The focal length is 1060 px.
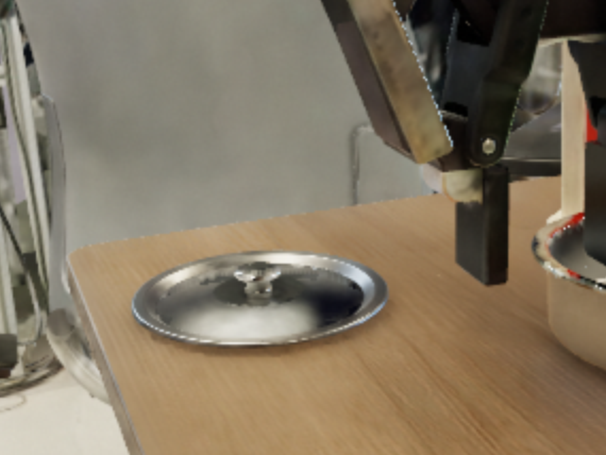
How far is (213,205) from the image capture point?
92.8cm

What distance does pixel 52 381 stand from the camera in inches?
78.29

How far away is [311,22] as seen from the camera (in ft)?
2.70

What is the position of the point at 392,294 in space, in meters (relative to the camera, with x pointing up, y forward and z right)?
(-0.025, 0.410, 0.034)

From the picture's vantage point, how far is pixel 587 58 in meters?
0.33

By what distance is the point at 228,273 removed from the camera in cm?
43.5

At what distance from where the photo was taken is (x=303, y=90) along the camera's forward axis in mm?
855

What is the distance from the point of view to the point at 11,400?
192.0 centimetres

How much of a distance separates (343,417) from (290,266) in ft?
0.43

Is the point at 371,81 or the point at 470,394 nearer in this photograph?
the point at 371,81

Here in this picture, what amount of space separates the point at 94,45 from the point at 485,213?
69.0cm

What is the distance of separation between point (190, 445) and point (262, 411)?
2.8 cm

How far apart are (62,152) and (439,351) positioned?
79.2 centimetres

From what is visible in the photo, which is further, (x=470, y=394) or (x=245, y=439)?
(x=470, y=394)

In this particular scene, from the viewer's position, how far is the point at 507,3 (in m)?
0.29

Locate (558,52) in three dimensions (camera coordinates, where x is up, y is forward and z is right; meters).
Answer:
(0.195, 1.188, 0.281)
